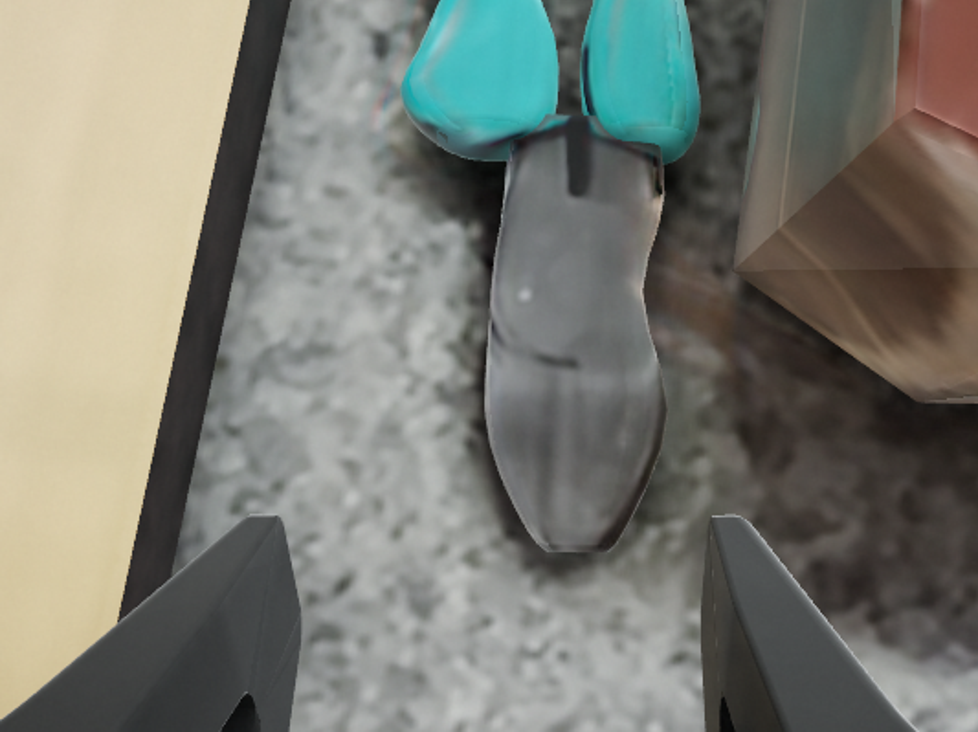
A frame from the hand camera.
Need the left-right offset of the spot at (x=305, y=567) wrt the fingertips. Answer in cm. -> It comes to 3 centimetres left.
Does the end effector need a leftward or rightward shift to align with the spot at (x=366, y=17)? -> I'd say left.
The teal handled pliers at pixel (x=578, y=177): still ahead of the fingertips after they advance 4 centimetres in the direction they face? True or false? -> True.
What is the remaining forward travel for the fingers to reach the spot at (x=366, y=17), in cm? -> That'd be 8 centimetres.
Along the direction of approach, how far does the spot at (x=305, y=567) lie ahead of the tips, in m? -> Estimated 0.03 metres.
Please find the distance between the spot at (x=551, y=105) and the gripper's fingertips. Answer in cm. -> Close to 6 centimetres.
